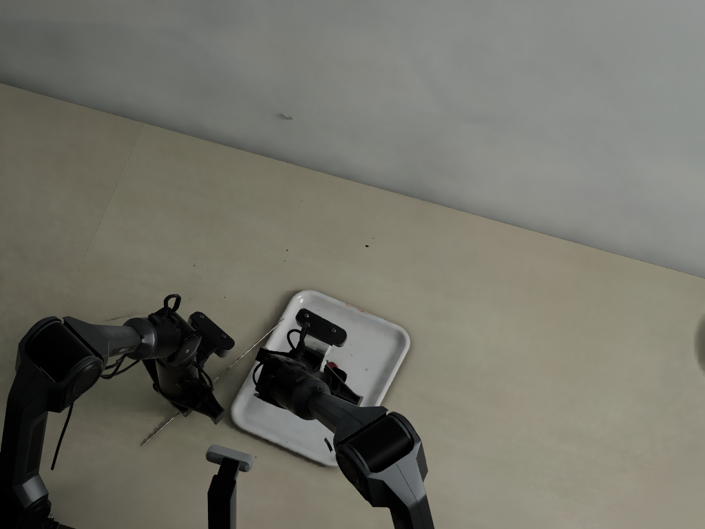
Q1. Check whether the distance from the camera to the spot at pixel (x=604, y=313) exceeds 570 centimetres.
A1. no

Q2. how far is the spot at pixel (x=694, y=175) from the spot at pixel (x=604, y=313) in real life
In centimeters, please. Don't use digits.
A2. twenty-nine centimetres

Q3. Distance of the spot at pixel (x=686, y=52) from the lens, in centimeters? Don't use digits.
A3. three hundred twenty-seven centimetres

Q4. The spot at pixel (x=291, y=285) is how far from the camera, in centimeters? Don't use digits.
A4. three hundred sixty-six centimetres

